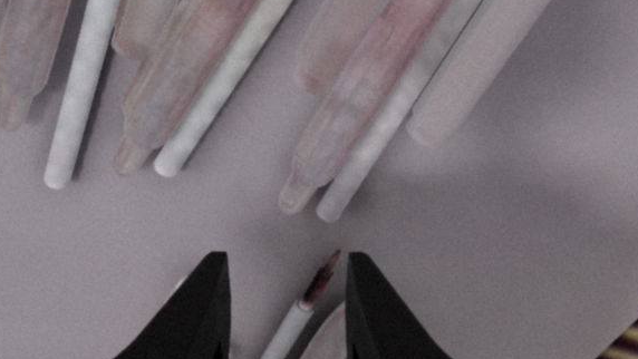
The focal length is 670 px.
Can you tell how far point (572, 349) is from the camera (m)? 0.204 meters.
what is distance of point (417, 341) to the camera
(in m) 0.081 meters.
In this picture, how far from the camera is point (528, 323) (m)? 0.198 meters.
